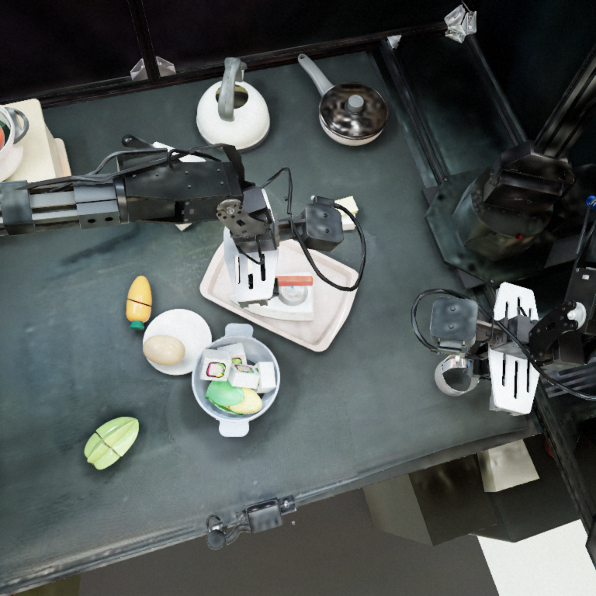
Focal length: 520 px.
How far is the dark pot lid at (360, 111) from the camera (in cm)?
91.9
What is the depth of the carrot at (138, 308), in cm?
79.5
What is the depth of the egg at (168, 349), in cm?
70.1
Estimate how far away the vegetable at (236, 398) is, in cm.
71.5
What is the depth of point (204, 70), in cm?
93.5
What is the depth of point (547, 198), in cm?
73.7
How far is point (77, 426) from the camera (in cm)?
72.7
